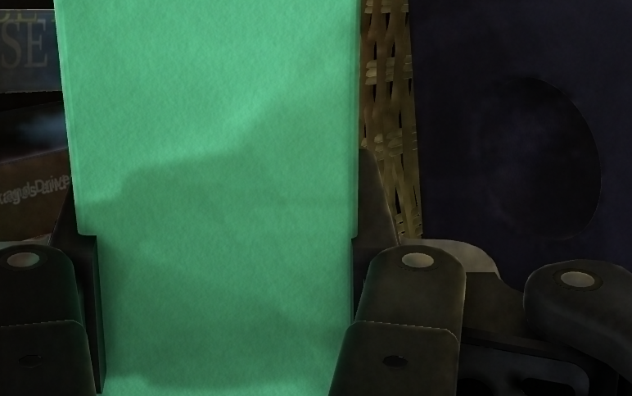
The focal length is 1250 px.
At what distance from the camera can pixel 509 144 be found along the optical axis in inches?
10.79

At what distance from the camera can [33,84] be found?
0.29 metres

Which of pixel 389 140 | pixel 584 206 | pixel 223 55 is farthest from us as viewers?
pixel 389 140

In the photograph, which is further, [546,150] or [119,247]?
[546,150]

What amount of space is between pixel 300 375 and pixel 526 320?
0.04 m

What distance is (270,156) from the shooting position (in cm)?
15.7

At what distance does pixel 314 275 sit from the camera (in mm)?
166

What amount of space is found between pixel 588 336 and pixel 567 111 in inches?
5.86

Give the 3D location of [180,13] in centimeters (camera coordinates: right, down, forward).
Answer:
(-1.6, -2.2, 14.8)

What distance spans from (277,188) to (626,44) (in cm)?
9.5

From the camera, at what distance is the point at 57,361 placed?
0.12m

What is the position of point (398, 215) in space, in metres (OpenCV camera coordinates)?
(0.021, 0.004, 0.321)

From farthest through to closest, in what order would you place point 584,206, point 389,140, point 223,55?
point 389,140 > point 584,206 > point 223,55

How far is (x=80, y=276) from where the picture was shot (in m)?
0.16

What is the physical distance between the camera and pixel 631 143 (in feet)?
0.76

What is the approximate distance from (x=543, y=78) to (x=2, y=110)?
0.15 metres

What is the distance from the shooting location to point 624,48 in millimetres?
228

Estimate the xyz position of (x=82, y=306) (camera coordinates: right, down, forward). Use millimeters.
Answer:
(-30, 14, 158)

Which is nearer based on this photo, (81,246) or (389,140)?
(81,246)

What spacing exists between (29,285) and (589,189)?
0.544 feet

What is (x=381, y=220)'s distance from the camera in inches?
6.62

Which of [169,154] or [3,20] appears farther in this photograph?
[3,20]
